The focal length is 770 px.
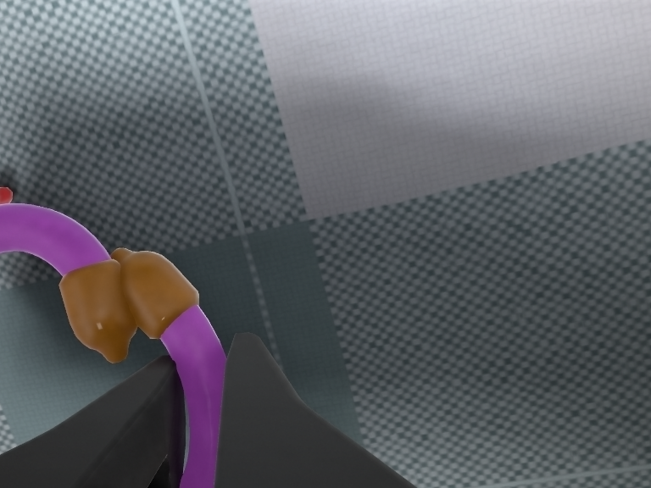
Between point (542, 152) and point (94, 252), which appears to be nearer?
point (94, 252)

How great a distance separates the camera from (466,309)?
0.15 m

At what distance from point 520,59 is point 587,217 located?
0.03 meters

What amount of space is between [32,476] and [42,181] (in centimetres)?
10.1

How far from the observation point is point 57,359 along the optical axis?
0.16 m

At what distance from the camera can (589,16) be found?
13.0 cm

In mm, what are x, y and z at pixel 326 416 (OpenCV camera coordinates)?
(0, 35, 157)

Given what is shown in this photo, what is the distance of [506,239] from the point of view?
14.2 cm

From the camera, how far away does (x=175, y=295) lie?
9.7 cm

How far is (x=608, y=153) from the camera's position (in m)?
0.14

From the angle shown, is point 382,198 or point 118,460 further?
point 382,198

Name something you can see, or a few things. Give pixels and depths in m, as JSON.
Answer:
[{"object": "purple bangle", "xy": [93, 293], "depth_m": 0.095}]

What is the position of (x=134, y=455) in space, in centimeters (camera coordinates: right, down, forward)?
(-1.9, 2.1, 7.5)

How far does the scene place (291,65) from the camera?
137 mm

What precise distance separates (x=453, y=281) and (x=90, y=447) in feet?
0.30

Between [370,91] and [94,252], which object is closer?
[94,252]

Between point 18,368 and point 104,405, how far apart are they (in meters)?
0.10

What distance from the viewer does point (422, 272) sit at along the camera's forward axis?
0.478 ft
